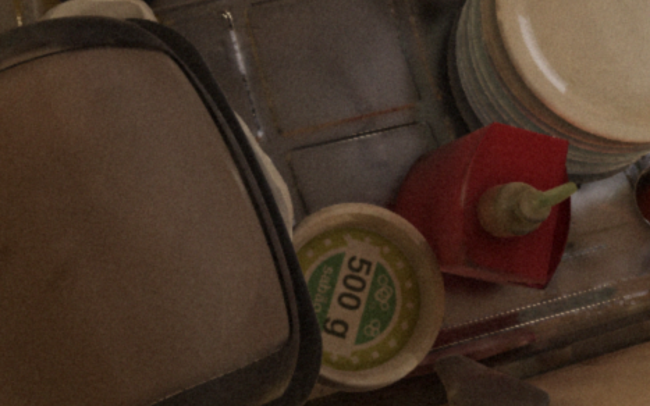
Give me the range from the camera to the bin lid at (99, 138). Answer in m.
approximately 0.337 meters
Looking at this photo, would you say the point at (92, 198) is nearer to the camera than the point at (159, 32)? True or false?
true
Camera-to-grey utensil at (482, 395) range? Answer in m.
approximately 0.501 meters
